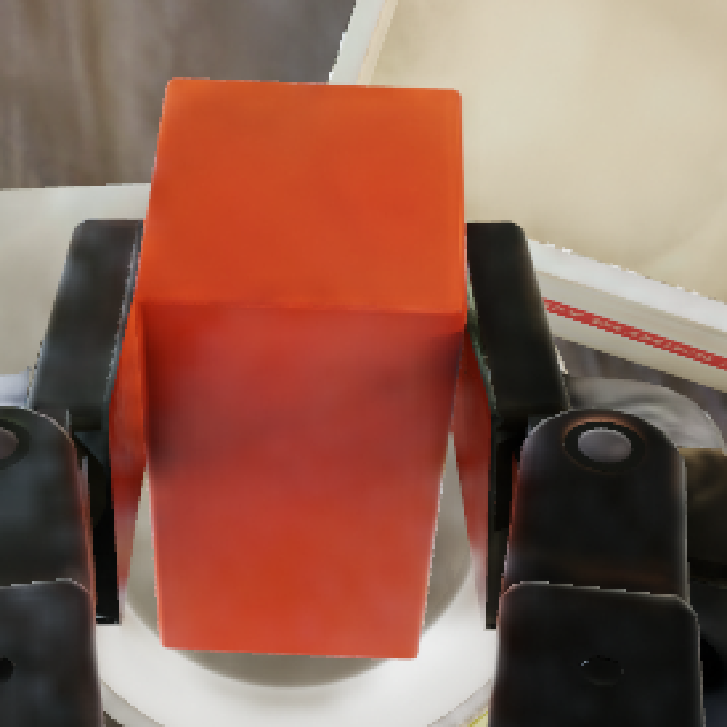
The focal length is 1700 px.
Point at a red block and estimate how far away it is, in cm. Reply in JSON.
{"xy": [314, 240], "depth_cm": 15.0}
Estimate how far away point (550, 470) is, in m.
0.122
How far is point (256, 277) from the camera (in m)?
0.147
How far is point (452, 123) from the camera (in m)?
0.161
